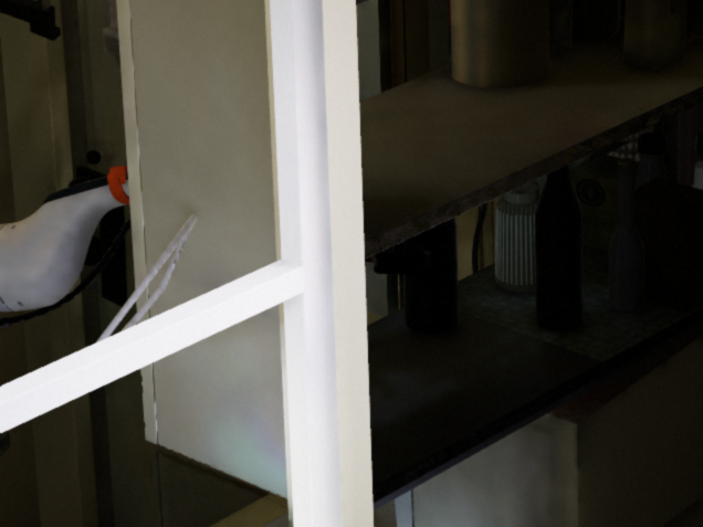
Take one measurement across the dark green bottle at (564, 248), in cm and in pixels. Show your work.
Real span ≈ 5.8 cm
Opposite edges: (534, 248), (582, 248)
Apparent span = 582 - 534 = 48 px
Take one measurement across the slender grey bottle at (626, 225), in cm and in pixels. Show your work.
Real span ≈ 19.9 cm
Opposite edges: (626, 157), (626, 310)
Apparent span = 310 - 157 = 153 px
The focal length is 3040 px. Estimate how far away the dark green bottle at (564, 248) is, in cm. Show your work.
Distance = focal length × real span / apparent span = 3040 × 5.8 / 48 = 367.3 cm
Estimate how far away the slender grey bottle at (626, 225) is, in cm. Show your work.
Distance = focal length × real span / apparent span = 3040 × 19.9 / 153 = 395.4 cm
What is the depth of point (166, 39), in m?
3.322
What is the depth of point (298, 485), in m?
3.193
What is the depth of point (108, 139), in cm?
506.3
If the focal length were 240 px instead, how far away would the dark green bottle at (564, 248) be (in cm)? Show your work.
Distance = focal length × real span / apparent span = 240 × 5.8 / 48 = 29.0 cm
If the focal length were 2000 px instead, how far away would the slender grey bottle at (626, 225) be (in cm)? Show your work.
Distance = focal length × real span / apparent span = 2000 × 19.9 / 153 = 260.1 cm
